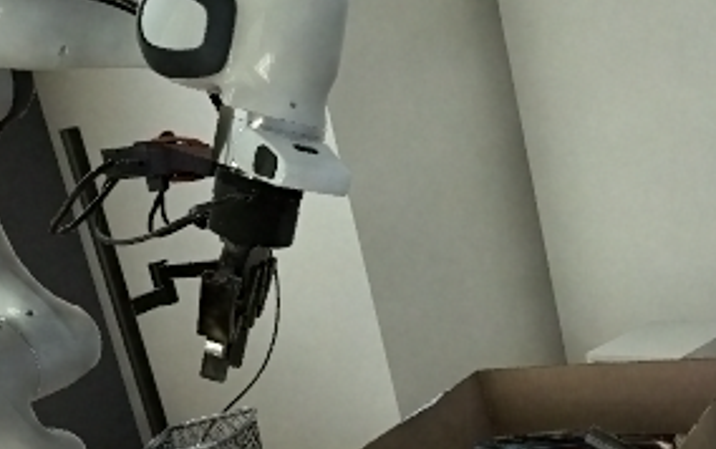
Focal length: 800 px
### Is the point at (692, 97) out past 90 cm from the camera?
yes

### Quick one: the point at (245, 276) nearer the lens than the point at (487, 296)?
yes

### Judging from the image, how far is the point at (487, 296) from the point at (321, 369)? Tell me briefly.
60 cm or so.

### For this image, determine the depth of the point at (349, 132). Tell me briefly.
It's about 232 cm away.

### Estimate the camera's range to the point at (374, 283). Tell me briefly.
Approximately 232 cm.

